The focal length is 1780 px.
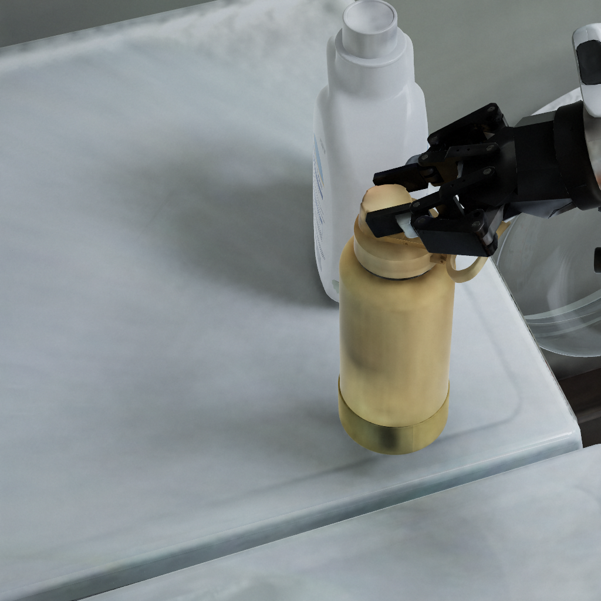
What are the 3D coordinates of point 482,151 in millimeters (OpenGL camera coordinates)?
(132, 108, -1292)

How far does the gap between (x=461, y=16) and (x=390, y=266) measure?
3.275 feet

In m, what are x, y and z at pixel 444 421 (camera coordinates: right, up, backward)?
(0.121, -0.102, -1.497)

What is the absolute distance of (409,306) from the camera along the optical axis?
1346 millimetres

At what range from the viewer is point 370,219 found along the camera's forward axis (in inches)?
51.66

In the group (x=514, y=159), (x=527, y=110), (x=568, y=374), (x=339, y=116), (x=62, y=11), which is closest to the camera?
(x=514, y=159)

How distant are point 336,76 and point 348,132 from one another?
49mm

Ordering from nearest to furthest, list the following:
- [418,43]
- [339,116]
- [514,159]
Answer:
[514,159] → [339,116] → [418,43]

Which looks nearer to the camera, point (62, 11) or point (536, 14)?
point (62, 11)

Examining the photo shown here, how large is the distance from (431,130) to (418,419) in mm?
986

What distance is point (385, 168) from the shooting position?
1.513m

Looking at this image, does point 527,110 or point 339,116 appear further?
point 527,110

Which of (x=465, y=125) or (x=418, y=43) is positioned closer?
(x=465, y=125)

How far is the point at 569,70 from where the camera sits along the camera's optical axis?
2.397 metres

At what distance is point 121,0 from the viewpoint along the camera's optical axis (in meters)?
2.055

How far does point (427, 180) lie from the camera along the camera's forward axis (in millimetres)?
1335

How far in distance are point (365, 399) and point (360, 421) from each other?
0.103 feet

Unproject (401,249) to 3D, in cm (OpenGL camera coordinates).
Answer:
(7.5, 3.8, -132.7)

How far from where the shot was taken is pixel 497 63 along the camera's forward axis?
7.679 feet

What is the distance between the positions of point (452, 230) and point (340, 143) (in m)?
0.278

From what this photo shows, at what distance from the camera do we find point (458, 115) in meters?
2.385

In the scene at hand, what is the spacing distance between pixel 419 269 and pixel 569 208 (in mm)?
126

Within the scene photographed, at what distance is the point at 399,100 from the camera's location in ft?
4.941
